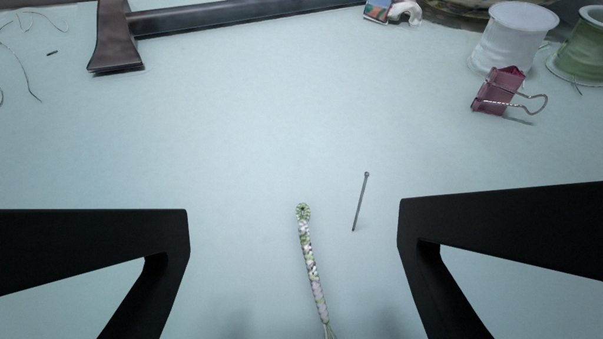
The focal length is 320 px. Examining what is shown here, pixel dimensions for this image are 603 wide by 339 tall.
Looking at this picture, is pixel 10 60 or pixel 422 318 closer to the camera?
pixel 422 318

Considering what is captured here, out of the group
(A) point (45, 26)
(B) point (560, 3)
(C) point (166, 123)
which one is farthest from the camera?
(B) point (560, 3)

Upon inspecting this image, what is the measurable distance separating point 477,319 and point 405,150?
155 mm

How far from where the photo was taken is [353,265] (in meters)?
0.155

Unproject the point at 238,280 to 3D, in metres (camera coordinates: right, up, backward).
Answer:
(-0.029, -0.052, -0.150)

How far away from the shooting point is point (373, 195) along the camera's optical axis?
0.603 ft

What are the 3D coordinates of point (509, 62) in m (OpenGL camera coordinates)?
(0.164, 0.085, -0.251)

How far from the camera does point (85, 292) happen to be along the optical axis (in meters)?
0.145

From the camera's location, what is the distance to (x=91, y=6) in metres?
0.351

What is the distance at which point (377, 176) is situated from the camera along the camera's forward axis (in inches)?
7.61

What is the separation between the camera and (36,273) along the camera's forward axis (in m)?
0.040

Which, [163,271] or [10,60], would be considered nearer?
[163,271]

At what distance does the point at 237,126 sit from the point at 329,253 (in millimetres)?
112

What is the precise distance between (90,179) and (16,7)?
11.95 inches

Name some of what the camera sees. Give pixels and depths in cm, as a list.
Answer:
- steel pin [364,186]: 14.4 cm
- white thread spool [510,42]: 24.2 cm
- pink binder clip [496,89]: 22.2 cm

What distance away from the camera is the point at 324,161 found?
7.91 inches

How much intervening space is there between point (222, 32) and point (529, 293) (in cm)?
31.3

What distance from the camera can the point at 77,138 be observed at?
0.212m
